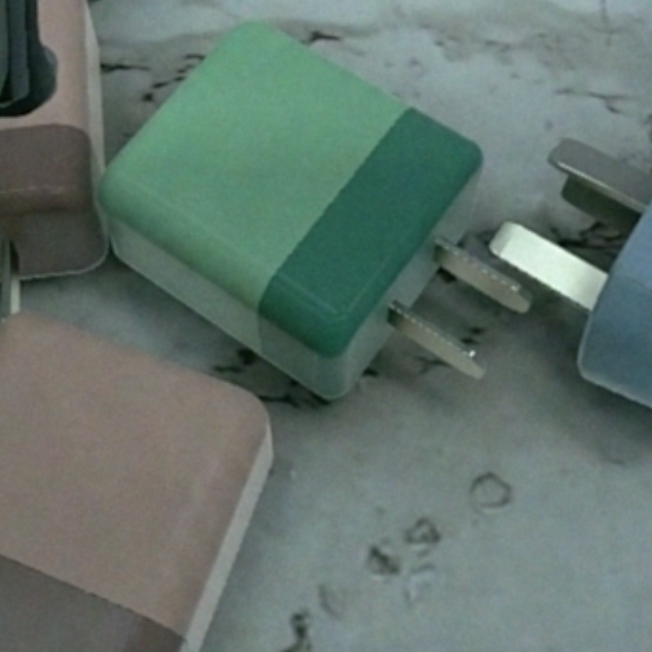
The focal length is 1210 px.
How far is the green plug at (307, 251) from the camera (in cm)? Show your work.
Real size: about 4.4 cm
Edge pixels: (244, 344), (409, 104)
Apparent size = sqrt((409 - 244)^2 + (344 - 104)^2) = 291 px
Distance = focal length * real size / apparent size = 1210 * 4.4 / 291 = 18.3 cm
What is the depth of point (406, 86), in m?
0.218
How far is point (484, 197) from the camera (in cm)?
20.5
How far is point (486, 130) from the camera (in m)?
0.212
